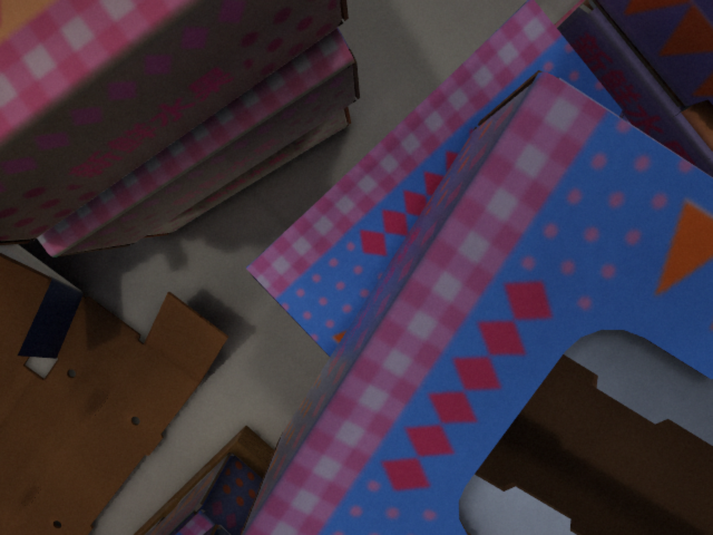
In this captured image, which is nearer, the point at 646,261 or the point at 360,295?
the point at 646,261

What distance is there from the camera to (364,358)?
0.16m

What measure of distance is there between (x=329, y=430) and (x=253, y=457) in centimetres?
34.0

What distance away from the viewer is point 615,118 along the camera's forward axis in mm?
140

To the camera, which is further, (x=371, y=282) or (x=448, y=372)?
(x=371, y=282)

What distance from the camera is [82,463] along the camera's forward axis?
48.4 centimetres

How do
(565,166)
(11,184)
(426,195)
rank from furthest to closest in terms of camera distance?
(426,195) > (11,184) > (565,166)

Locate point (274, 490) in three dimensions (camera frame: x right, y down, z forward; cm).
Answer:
(-3.8, 10.3, 16.9)

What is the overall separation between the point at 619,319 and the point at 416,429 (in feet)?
0.32

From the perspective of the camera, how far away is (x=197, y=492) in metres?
0.41

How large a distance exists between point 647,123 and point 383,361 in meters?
0.26

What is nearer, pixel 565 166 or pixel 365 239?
pixel 565 166

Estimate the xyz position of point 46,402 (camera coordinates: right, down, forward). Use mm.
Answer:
(-399, 174, 475)

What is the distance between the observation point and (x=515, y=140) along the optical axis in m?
0.14

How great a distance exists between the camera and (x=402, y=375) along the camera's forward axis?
15.8 centimetres

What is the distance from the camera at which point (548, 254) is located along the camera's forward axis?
0.487ft

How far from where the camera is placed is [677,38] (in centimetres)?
19.8

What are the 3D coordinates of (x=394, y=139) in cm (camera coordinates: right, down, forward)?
(2.5, -8.2, 23.6)

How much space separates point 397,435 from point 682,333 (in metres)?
0.12

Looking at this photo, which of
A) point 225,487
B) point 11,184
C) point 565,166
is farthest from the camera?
point 225,487

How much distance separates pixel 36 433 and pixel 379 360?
0.56m

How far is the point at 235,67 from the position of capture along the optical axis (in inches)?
7.77

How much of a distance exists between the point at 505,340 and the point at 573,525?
0.690ft
